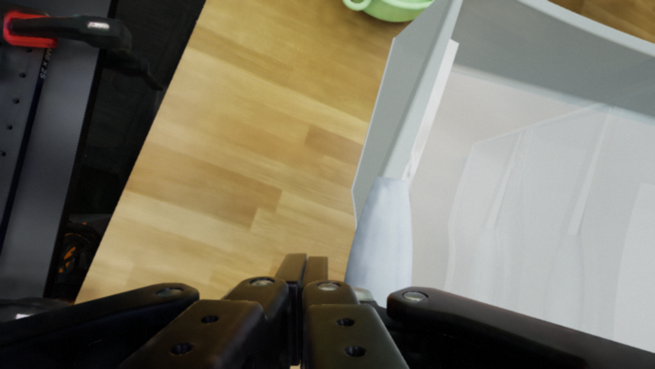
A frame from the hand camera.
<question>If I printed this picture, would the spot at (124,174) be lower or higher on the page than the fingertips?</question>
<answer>higher</answer>
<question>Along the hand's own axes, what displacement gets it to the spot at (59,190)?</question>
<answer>left by 9.9 inches / up by 0.8 inches / forward by 8.9 inches</answer>
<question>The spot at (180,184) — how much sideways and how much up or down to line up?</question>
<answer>left by 5.7 inches / up by 0.9 inches</answer>
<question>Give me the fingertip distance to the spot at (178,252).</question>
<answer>11.3 inches</answer>
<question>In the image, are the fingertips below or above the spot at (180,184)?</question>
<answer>below</answer>
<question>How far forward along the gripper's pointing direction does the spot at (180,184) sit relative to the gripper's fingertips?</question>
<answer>10.0 inches</answer>
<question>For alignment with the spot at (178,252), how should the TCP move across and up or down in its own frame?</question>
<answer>left by 5.7 inches / down by 1.8 inches</answer>
